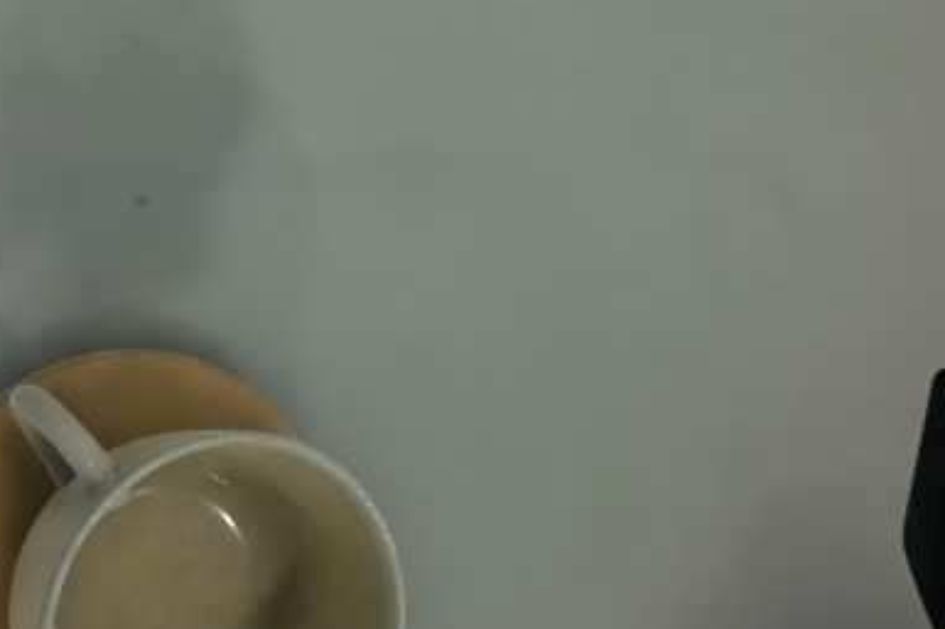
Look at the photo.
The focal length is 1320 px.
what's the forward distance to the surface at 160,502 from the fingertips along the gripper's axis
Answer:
approximately 0.083 m
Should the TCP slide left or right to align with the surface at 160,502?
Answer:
left
